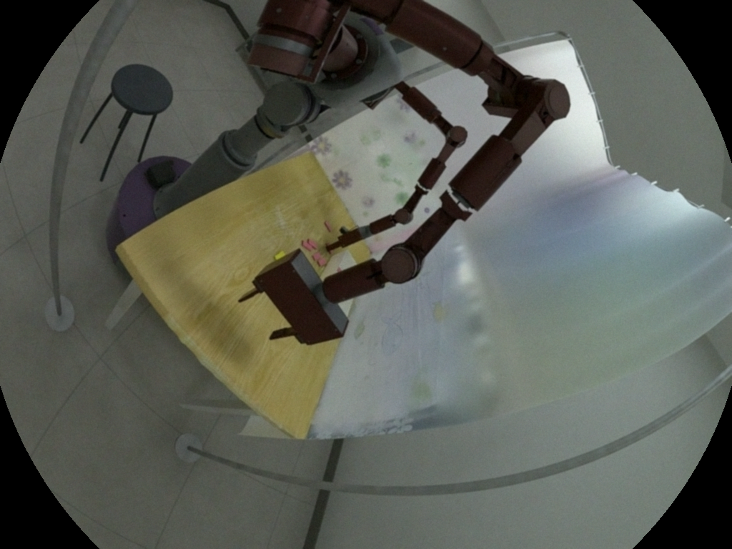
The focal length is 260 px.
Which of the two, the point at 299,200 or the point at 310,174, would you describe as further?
the point at 310,174

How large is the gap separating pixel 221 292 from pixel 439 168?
759mm

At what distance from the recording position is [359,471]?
4.445ft

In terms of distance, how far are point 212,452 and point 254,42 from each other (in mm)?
1428

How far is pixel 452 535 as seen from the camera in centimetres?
77.9

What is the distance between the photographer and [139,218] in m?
0.693

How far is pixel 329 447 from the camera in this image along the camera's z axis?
157.3cm

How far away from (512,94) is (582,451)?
1.514 metres

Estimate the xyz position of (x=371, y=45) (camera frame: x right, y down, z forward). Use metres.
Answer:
(0.011, -0.451, 0.381)

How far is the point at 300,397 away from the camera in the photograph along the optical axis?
617 mm

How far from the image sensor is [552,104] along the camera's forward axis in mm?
257

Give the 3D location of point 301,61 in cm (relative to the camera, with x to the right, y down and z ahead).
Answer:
(-8.4, -27.5, 25.6)

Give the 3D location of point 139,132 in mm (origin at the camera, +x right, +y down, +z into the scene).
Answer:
(-1293, -811, 952)

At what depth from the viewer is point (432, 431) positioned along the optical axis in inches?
54.74

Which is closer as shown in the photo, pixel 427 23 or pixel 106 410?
pixel 427 23

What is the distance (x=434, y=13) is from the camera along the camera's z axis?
21.5cm

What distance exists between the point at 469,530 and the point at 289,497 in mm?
1002

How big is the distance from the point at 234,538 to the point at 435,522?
100.9cm

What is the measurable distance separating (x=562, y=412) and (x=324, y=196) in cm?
167.9

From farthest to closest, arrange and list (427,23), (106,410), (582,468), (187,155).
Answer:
1. (187,155)
2. (582,468)
3. (106,410)
4. (427,23)

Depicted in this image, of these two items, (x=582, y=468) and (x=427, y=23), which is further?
(x=582, y=468)

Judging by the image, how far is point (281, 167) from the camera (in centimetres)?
88.5

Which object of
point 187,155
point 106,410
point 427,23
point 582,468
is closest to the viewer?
point 427,23
